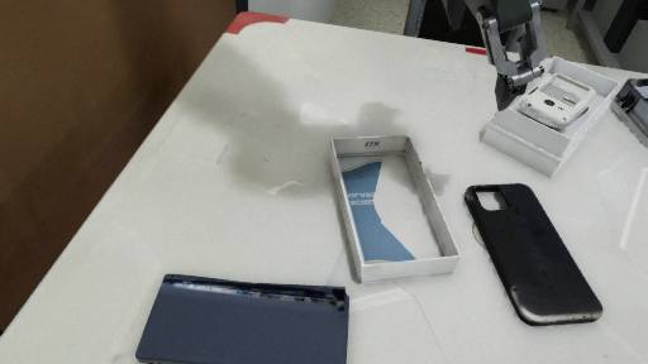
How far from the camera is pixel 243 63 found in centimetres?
64.7

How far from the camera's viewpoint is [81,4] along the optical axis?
2.054 feet

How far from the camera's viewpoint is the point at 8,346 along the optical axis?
34.5 centimetres

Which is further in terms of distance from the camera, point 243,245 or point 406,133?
point 406,133

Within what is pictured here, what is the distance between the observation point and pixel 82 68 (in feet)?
2.157

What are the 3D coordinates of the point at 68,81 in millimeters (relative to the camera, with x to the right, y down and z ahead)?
(-351, -138, 637)

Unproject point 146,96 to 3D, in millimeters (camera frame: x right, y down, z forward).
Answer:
(-319, -153, 831)

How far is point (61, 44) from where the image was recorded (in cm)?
60.8

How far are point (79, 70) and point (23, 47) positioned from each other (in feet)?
0.330

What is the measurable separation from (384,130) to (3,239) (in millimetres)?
501

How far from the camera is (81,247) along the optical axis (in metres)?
0.412

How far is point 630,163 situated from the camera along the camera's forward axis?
0.550 metres

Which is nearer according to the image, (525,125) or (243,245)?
(243,245)

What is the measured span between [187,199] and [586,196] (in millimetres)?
424

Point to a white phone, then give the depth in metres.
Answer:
(562, 111), 0.524 metres

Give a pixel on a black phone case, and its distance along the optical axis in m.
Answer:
[546,287], 0.401 m

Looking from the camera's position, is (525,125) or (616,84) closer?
(525,125)

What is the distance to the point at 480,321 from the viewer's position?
387 millimetres

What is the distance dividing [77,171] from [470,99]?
0.581m
